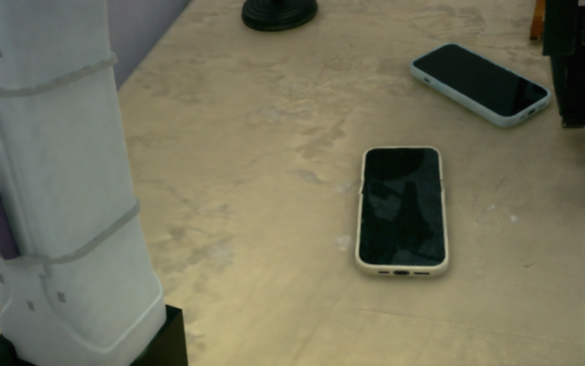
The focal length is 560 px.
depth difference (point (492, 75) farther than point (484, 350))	22.4 cm
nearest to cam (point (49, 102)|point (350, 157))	Point (49, 102)
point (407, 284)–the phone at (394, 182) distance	10.7 cm
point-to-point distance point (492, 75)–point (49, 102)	53.9 cm
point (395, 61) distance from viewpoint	69.8 cm
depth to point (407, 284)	45.4 cm
